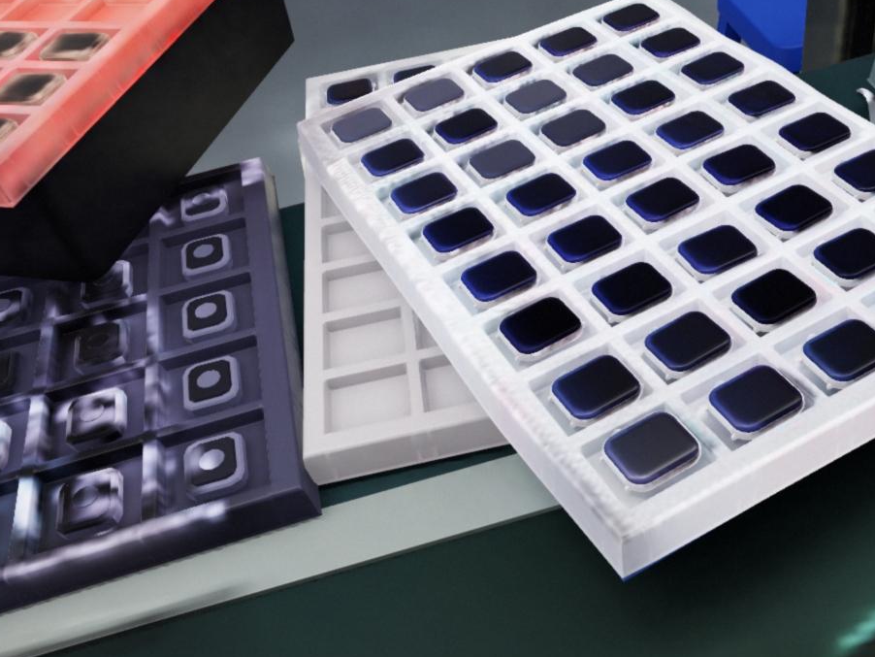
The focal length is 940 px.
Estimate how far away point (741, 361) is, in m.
0.513
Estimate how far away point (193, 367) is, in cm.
63.5
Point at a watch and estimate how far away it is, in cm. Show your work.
Position in the image: (562, 323)
Edges: (507, 345), (573, 310)
Size in pixels = √((573 - 507)² + (345 - 310)²) = 75 px
Real size ≈ 4.4 cm
Depth = focal length × real size / size in pixels = 940 × 4.4 / 75 = 55.1 cm
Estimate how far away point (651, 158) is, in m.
0.648
